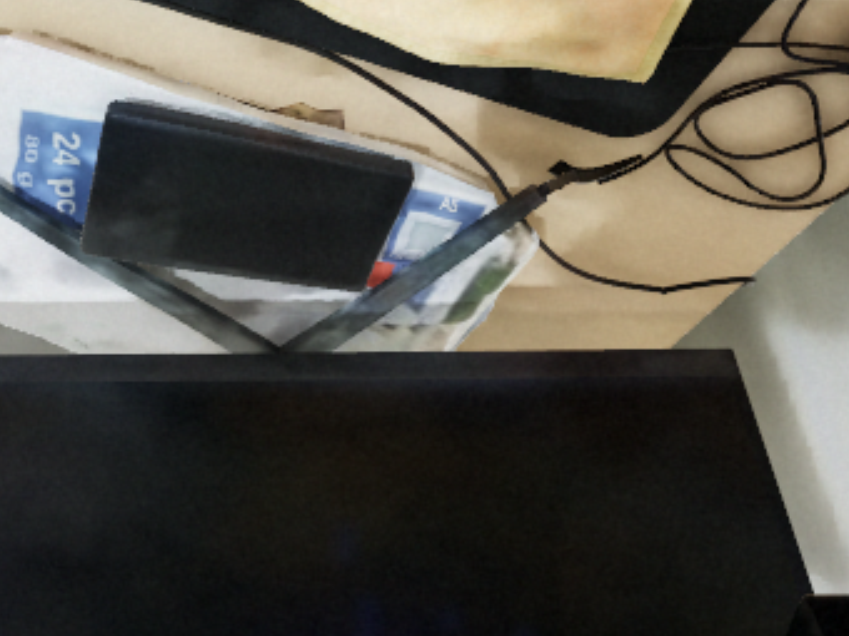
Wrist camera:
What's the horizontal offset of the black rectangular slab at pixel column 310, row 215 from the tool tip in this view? My estimate is 2.7 cm to the left.
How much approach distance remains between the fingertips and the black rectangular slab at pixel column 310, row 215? 38.4 cm forward.
